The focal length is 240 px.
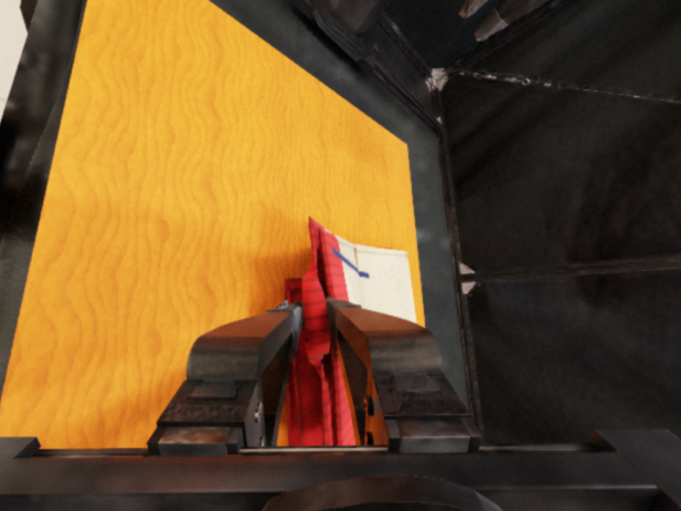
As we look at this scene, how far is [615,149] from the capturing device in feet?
1.749

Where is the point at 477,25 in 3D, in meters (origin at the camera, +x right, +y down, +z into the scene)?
(0.326, -0.569, 0.649)

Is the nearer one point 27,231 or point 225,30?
point 27,231

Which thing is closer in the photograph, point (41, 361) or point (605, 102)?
point (41, 361)

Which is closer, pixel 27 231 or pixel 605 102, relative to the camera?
pixel 27 231

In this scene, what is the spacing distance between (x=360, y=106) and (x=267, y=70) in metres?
0.314

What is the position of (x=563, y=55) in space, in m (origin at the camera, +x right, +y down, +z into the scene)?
(0.480, -0.441, 0.602)

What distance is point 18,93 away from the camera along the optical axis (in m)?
0.153

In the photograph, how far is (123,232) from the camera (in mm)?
119

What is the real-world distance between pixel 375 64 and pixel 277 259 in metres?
0.527

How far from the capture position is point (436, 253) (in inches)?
24.17

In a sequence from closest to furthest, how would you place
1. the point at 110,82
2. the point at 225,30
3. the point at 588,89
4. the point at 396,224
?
the point at 110,82, the point at 225,30, the point at 396,224, the point at 588,89

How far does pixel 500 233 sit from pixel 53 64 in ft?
2.543

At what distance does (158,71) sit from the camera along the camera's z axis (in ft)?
0.471

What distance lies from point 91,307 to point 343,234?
0.193 m

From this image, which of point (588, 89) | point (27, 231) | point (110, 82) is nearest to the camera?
point (110, 82)

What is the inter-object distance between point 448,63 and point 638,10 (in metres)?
0.343

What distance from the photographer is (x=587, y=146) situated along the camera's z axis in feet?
1.829

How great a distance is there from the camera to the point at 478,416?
0.585 m

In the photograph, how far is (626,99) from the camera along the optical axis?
0.527 metres

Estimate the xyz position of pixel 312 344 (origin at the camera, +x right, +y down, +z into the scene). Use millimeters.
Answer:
(-17, 48, 129)

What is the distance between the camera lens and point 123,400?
0.360 ft

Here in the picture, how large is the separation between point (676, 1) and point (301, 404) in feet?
2.913
